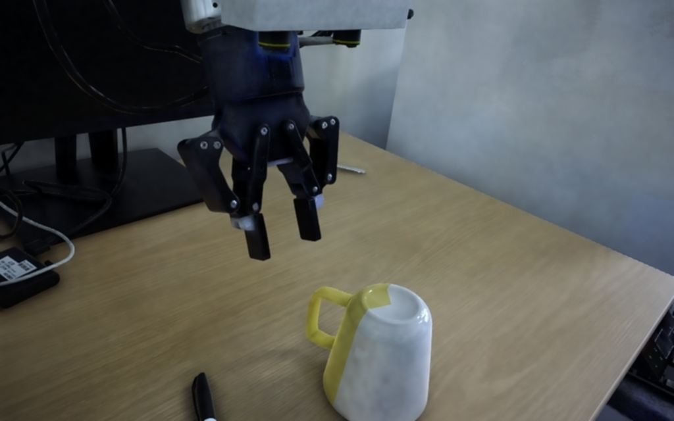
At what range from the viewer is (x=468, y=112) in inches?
43.24

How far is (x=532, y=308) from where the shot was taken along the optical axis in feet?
1.99

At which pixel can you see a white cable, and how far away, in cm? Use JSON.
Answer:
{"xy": [0, 285], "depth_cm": 50.8}

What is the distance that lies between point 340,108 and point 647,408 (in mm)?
892

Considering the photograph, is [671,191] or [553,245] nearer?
[553,245]

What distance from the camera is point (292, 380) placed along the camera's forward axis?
1.521ft

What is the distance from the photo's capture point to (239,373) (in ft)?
1.52

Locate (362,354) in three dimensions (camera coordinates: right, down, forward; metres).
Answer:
(0.021, 0.120, 0.404)

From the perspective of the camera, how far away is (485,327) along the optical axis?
1.844 feet

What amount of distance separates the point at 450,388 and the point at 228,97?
34.4 centimetres

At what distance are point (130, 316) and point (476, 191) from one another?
63.4cm

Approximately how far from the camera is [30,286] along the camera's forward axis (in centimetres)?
51.9

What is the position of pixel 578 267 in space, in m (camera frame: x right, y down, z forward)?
(0.351, 0.083, 0.703)

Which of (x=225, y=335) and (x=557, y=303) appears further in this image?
(x=557, y=303)

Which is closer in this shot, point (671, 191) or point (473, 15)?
point (671, 191)

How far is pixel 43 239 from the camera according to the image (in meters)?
0.61

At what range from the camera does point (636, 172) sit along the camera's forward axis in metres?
0.89

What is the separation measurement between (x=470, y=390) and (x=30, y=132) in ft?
1.88
